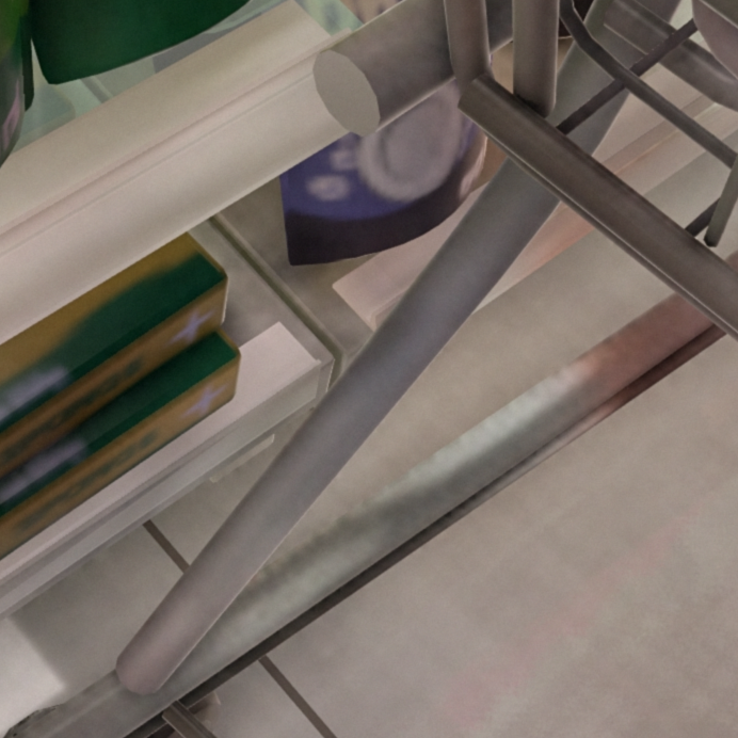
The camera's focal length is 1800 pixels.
The range from the camera to the shopping cart at (736, 7) is 22 centimetres.
Seen from the camera, the spot at (191, 247) lies at a depth of 51 centimetres.
In the depth comparison of the spot at (45, 43) and the spot at (680, 437), the closer one is the spot at (45, 43).
From where the picture was taken, the spot at (707, 37) is about 27 centimetres away.
Between the spot at (500, 712) and the spot at (476, 249), the one closer to the camera is the spot at (476, 249).
Measured from the camera, the spot at (419, 361) is 47 centimetres away.
